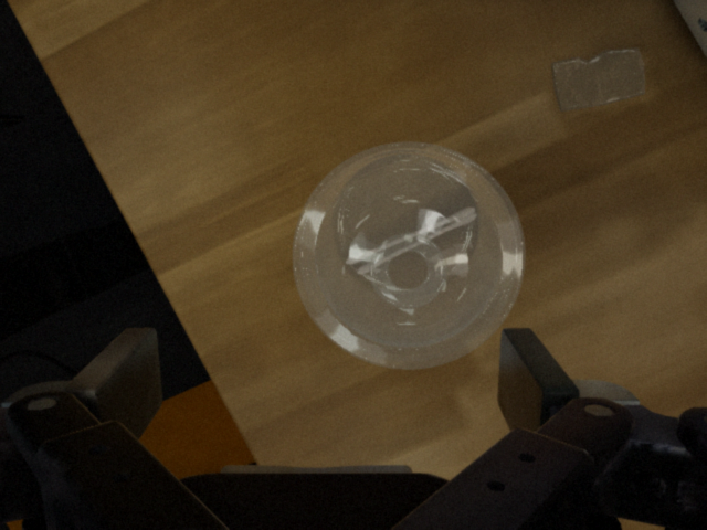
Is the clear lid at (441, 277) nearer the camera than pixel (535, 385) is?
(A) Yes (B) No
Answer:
B
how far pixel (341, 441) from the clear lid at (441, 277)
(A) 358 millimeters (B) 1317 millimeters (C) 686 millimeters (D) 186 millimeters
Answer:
D
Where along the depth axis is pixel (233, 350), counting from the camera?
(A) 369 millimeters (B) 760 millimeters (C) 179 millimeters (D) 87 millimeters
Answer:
A
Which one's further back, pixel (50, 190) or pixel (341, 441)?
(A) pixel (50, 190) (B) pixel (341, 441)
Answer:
A
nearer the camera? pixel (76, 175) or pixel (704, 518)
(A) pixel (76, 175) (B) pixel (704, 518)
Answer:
B
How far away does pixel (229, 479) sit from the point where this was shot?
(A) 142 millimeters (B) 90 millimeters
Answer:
B
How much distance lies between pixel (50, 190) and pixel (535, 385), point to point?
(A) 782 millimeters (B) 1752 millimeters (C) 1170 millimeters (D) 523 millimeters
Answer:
C
